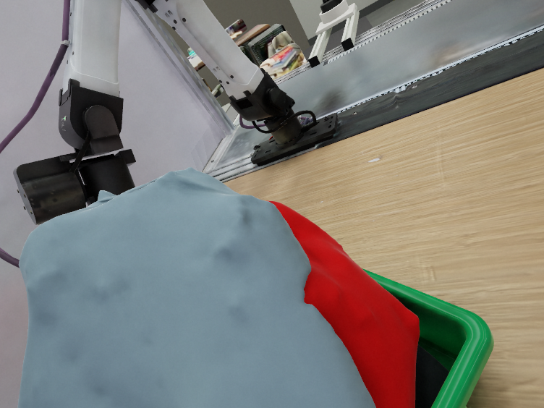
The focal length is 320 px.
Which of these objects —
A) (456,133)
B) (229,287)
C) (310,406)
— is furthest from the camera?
(456,133)

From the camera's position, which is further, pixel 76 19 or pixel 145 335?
pixel 76 19

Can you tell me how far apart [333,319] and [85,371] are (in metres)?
0.129

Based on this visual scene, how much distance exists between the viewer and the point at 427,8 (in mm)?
848

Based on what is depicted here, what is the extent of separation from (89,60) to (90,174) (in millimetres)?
138

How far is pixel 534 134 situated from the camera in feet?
1.203

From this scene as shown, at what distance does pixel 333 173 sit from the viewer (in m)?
0.527

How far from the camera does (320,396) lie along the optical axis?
140 mm

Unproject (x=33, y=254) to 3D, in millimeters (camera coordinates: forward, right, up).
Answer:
(179, -135, -29)

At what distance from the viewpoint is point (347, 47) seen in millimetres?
951

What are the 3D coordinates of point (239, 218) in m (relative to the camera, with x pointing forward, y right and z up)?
(0.169, -0.017, -0.008)

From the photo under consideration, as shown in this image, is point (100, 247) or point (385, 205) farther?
point (385, 205)

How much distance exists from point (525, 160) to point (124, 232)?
40.4 cm

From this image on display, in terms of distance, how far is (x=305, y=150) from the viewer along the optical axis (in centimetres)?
63.7

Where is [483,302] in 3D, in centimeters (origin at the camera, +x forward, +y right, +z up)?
(27.0, 18.0, -8.4)

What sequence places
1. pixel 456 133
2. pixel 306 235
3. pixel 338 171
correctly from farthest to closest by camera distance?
pixel 338 171 → pixel 456 133 → pixel 306 235

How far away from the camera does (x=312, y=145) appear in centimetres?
63.3

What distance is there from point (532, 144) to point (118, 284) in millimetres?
435

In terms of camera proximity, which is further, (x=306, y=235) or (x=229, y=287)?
(x=306, y=235)

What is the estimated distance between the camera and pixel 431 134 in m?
0.466

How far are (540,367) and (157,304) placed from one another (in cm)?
26.1

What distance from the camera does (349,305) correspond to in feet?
0.614

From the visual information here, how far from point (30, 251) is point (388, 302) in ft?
0.744
